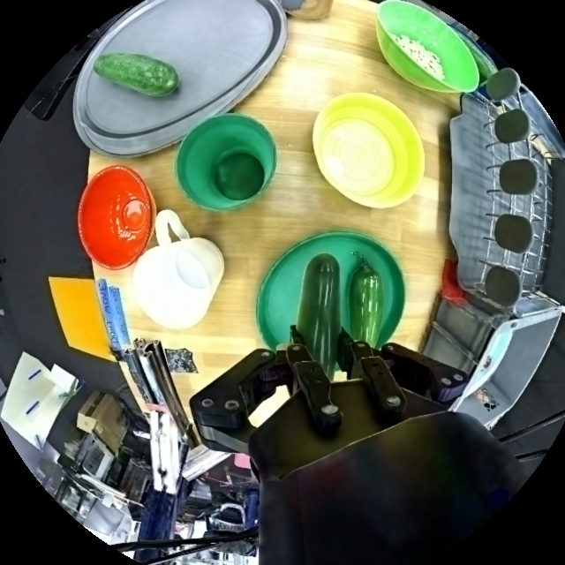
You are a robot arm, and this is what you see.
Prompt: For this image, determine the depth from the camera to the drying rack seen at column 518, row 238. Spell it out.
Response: one hundred twenty-one millimetres

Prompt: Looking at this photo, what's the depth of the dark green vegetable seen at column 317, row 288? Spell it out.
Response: one hundred thirty-six millimetres

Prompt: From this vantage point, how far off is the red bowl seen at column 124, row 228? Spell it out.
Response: two hundred fourteen millimetres

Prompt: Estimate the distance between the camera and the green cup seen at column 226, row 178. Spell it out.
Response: two hundred seven millimetres

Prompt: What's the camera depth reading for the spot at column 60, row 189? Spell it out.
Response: seven hundred seventy millimetres

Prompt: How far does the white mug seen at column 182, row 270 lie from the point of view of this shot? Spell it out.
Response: two hundred thirty-seven millimetres

